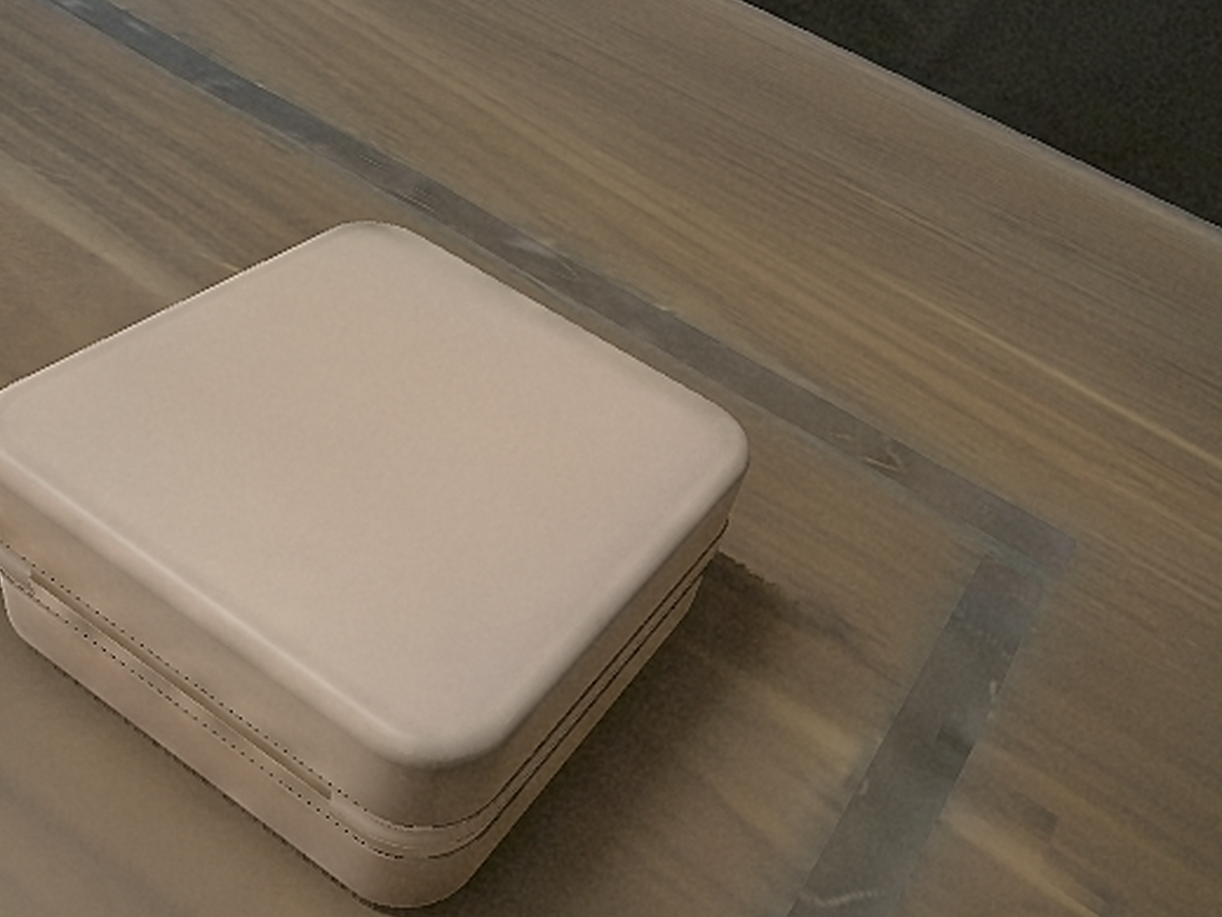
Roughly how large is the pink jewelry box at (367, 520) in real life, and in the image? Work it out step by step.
Actual size ≈ 10.4 cm
Endpoints: (120, 331), (610, 706)
Apparent size = √((610 - 120)² + (706 - 331)²) = 617 px
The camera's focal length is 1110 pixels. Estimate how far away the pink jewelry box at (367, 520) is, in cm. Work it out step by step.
Distance = focal length · actual size / apparent size = 1110 · 10.4 / 617 = 18.7 cm
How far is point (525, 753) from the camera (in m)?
0.166
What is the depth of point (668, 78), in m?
0.431
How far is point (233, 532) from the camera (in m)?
0.163
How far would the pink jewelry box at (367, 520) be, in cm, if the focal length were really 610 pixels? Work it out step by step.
Distance = focal length · actual size / apparent size = 610 · 10.4 / 617 = 10.3 cm
